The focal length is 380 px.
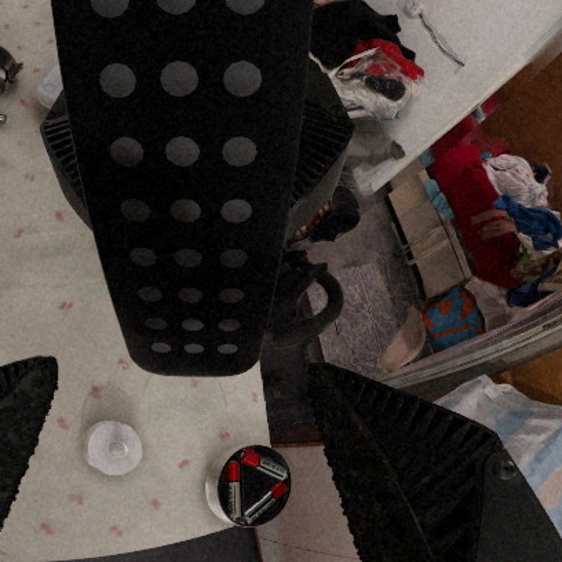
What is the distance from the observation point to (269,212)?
0.266 feet

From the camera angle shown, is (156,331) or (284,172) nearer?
(284,172)

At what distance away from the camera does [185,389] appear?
27.4cm

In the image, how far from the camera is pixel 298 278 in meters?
0.960

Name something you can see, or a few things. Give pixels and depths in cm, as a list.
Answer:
- black remote control (193,219): 7.9 cm
- black upright appliance (291,277): 96.6 cm
- white tea light (121,440): 21.5 cm
- round puck light (216,497): 23.8 cm

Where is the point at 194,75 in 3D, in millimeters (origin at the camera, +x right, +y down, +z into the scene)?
(-14, -34, 55)

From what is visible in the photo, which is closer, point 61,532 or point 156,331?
point 156,331

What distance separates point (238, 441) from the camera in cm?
28.7

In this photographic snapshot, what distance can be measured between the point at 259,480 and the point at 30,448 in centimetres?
22.1

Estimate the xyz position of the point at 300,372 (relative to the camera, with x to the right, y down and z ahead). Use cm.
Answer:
(10.6, 44.8, 181.8)

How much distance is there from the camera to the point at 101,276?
25.9 cm

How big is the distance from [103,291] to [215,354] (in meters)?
0.169

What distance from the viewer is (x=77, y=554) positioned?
0.182 metres

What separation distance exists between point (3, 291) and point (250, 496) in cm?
22.7

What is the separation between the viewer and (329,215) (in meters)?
1.359

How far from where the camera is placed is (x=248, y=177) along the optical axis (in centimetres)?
7.3

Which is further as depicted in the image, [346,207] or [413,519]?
[346,207]

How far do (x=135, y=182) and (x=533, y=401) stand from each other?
1.316m
